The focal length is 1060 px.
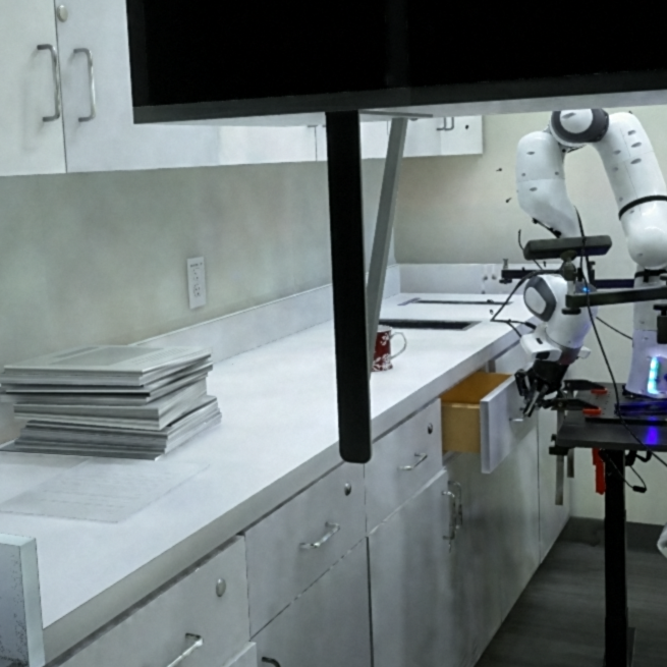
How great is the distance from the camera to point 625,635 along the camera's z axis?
2499 mm

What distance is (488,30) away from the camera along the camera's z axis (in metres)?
0.81

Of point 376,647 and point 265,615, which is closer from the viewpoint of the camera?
point 265,615

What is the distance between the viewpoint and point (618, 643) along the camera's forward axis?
250.6 centimetres

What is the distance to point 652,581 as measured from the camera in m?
3.34

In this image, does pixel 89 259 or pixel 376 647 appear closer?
pixel 376 647

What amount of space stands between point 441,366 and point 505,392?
0.16 metres

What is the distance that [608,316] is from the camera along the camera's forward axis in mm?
3508

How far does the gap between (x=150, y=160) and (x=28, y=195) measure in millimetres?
350

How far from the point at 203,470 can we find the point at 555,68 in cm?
105.3

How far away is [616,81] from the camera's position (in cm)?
78.2

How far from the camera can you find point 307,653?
1746 millimetres

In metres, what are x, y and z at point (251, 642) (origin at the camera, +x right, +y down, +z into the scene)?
(-0.120, 0.448, 1.559)

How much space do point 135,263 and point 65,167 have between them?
75.8cm

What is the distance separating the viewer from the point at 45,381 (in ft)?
5.94

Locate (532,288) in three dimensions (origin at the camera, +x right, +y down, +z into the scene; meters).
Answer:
(0.445, -0.101, 2.398)

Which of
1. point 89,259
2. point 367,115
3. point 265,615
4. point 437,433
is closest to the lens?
point 367,115
